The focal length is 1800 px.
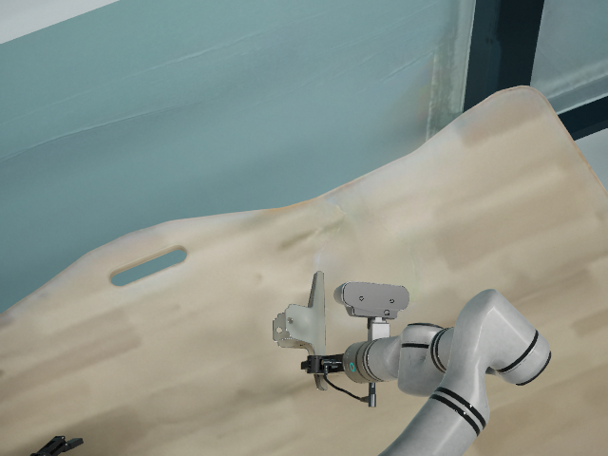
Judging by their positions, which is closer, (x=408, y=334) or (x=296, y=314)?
(x=408, y=334)

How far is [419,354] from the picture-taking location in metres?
2.245

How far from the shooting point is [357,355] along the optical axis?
2.389 m

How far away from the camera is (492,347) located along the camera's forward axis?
2046 mm

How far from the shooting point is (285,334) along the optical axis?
2.588 m

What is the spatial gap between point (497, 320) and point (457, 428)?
0.132m

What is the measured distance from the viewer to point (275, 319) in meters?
2.596

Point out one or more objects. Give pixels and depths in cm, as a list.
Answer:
- silver metal bulldog clip (303, 323): 257.2 cm

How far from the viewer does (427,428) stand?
2.018 meters

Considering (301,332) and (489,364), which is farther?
(301,332)

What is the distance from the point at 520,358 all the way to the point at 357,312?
0.367 m

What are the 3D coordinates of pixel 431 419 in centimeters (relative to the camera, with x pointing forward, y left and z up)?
(202.3, -14.4, -21.5)

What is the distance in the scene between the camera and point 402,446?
2015mm

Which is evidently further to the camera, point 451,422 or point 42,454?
point 42,454

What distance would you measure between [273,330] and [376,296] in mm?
250

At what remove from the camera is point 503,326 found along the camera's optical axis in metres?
2.047

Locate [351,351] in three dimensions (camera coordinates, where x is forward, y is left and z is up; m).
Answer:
(2.413, -0.064, -0.166)

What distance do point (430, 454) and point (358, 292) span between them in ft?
1.359
